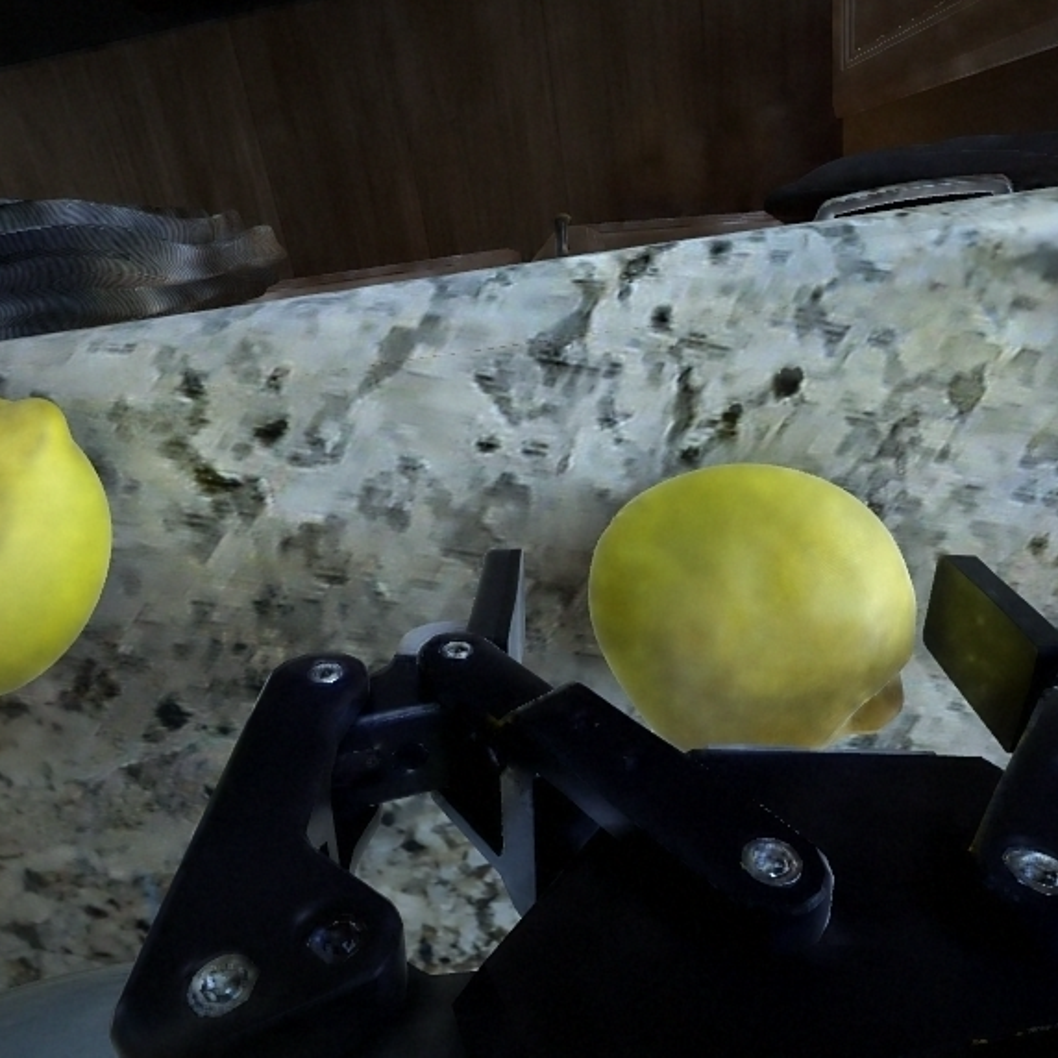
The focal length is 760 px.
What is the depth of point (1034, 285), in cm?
16.3
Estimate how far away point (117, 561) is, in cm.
19.2
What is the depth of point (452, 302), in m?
0.170
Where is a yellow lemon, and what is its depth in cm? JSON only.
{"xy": [792, 592], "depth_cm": 13.0}
